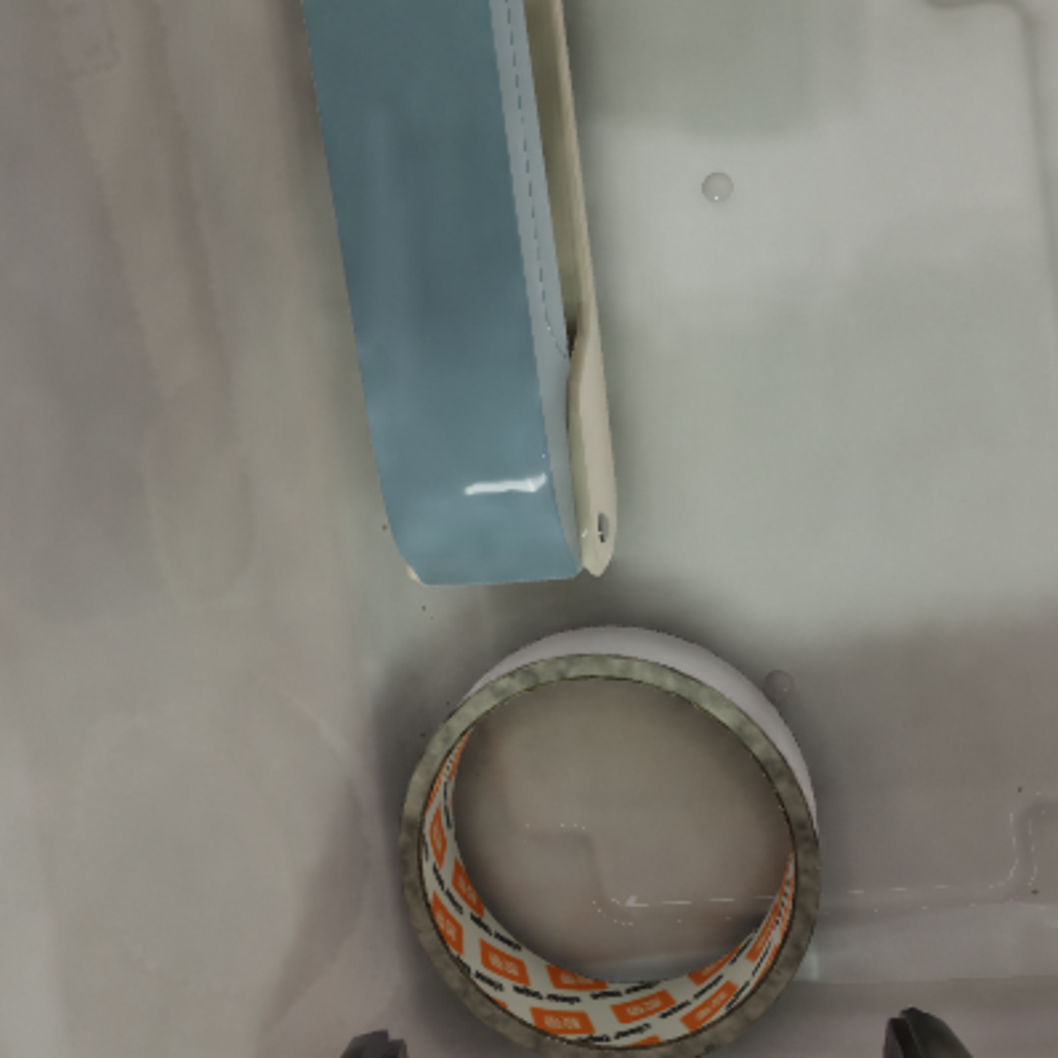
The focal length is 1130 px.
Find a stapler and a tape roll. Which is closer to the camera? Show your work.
Stapler: pixel (514, 413), depth ≈ 19.9 cm
Tape roll: pixel (447, 915), depth ≈ 24.7 cm
Compare the depths: 19.9 < 24.7
Closer to the camera: stapler
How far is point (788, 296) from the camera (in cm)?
24.6
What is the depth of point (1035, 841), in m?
0.247
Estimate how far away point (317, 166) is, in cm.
25.9
